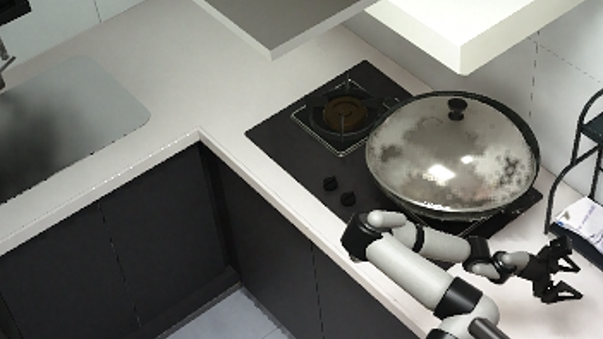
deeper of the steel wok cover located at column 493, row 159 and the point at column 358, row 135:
point at column 358, row 135
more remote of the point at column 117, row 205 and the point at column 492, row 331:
point at column 117, row 205
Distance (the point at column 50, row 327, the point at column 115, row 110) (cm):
68
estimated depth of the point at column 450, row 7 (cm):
198
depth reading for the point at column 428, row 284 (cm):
190
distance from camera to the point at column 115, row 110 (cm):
305
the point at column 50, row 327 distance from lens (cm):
312
